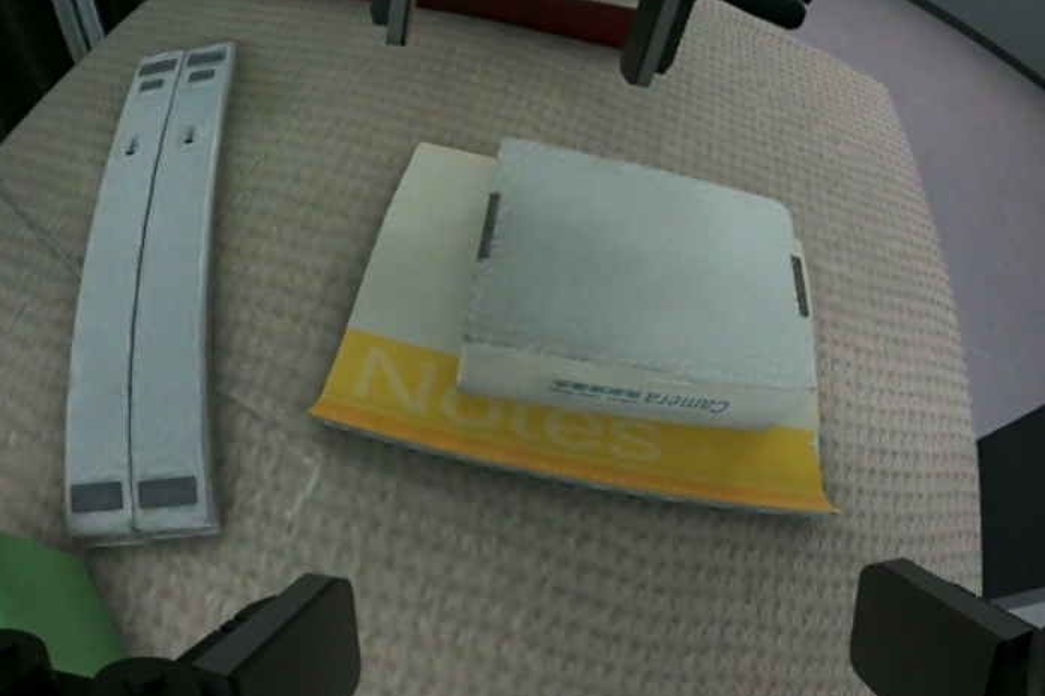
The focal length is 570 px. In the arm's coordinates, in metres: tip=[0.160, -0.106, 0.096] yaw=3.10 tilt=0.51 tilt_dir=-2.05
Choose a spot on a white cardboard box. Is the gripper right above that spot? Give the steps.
White cardboard box: at (614, 239)
Where the gripper would land: (513, 617)
Error right in the picture ≈ 0.025 m
Error up in the picture ≈ 0.129 m
Picture right, in the arm's axes = (cos(yaw), sin(yaw)) = (cos(3.10), sin(3.10)) = (-0.999, 0.042)
Picture up, in the arm's axes = (-sin(yaw), cos(yaw)) = (-0.042, -0.999)
Move = error right × picture right + error up × picture up = 0.025 × (-0.999, 0.042) + 0.129 × (-0.042, -0.999) = (-0.030, -0.128) m
New position = tip + move = (0.160, -0.106) + (-0.030, -0.128) = (0.130, -0.234) m
Distance to move = √((-0.030)² + (-0.128)²) = 0.131 m
Lined up (within 0.02 m)? 0.131 ≥ 0.02, so no
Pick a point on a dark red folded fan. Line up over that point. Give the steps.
Dark red folded fan: at (581, 5)
Where the gripper would land: (513, 617)
Error right in the picture ≈ 0.021 m
Error up in the picture ≈ 0.334 m
Picture right, in the arm's axes = (cos(yaw), sin(yaw)) = (cos(3.10), sin(3.10)) = (-0.999, 0.042)
Picture up, in the arm's axes = (-sin(yaw), cos(yaw)) = (-0.042, -0.999)
Move = error right × picture right + error up × picture up = 0.021 × (-0.999, 0.042) + 0.334 × (-0.042, -0.999) = (-0.035, -0.333) m
New position = tip + move = (0.160, -0.106) + (-0.035, -0.333) = (0.125, -0.439) m
Distance to move = √((-0.035)² + (-0.333)²) = 0.335 m
Already lined up (within 0.02 m)? 0.335 ≥ 0.02, so no
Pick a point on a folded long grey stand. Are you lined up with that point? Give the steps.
Folded long grey stand: at (123, 356)
Where the gripper would land: (513, 617)
Error right in the picture ≈ -0.156 m
Error up in the picture ≈ 0.071 m
Picture right, in the arm's axes = (cos(yaw), sin(yaw)) = (cos(3.10), sin(3.10)) = (-0.999, 0.042)
Picture up, in the arm's axes = (-sin(yaw), cos(yaw)) = (-0.042, -0.999)
Move = error right × picture right + error up × picture up = -0.156 × (-0.999, 0.042) + 0.071 × (-0.042, -0.999) = (0.153, -0.077) m
New position = tip + move = (0.160, -0.106) + (0.153, -0.077) = (0.313, -0.183) m
Distance to move = √(0.153² + (-0.077)²) = 0.171 m
Lined up (within 0.02 m)? 0.171 ≥ 0.02, so no
